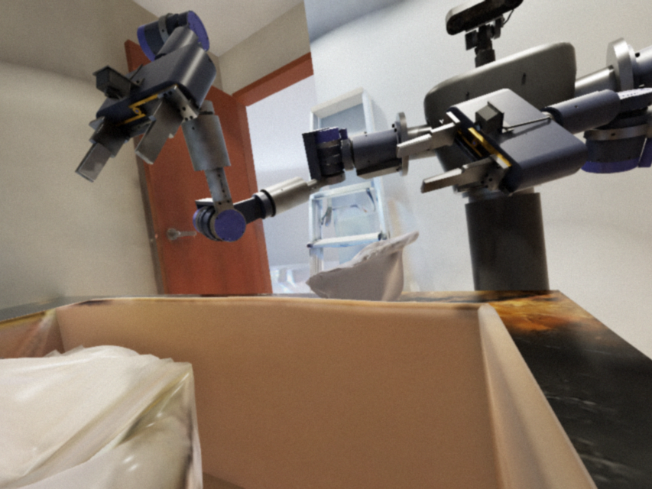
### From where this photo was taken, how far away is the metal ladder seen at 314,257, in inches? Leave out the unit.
49

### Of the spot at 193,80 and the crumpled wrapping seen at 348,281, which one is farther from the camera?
spot at 193,80

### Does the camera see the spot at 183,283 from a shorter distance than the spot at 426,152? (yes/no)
no

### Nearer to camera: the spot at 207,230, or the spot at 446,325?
spot at 446,325

